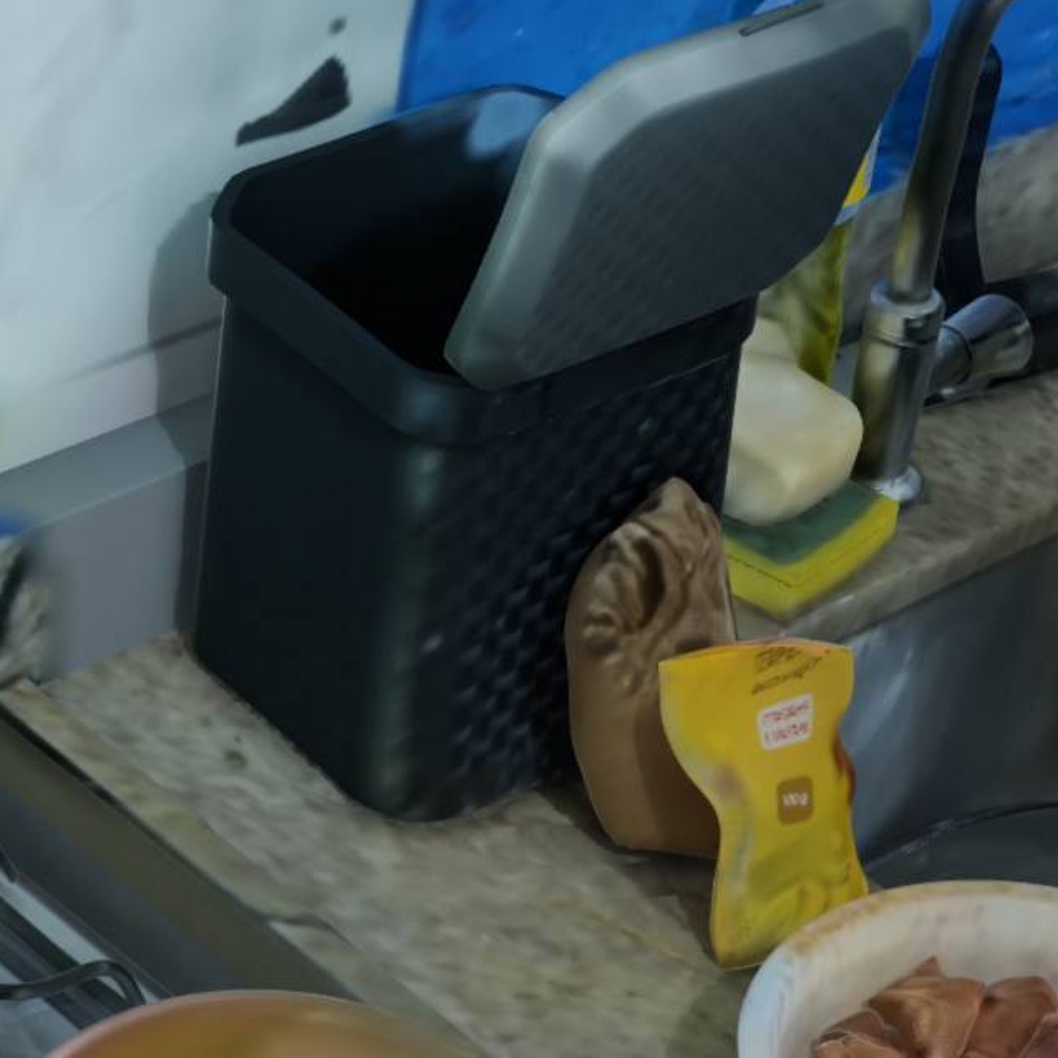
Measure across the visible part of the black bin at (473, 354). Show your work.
True size ≈ 20.9 cm
Opposite edges: (213, 207), (732, 425)
Apparent size = √((732 - 213)² + (425 - 207)²) = 563 px
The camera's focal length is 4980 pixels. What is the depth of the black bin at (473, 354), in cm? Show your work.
Distance = focal length × true size / apparent size = 4980 × 20.9 / 563 = 184.9 cm
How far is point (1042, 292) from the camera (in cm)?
217.1
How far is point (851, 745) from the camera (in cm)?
205.2
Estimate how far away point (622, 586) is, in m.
1.789
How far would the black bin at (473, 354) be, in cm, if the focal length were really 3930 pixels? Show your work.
Distance = focal length × true size / apparent size = 3930 × 20.9 / 563 = 145.9 cm
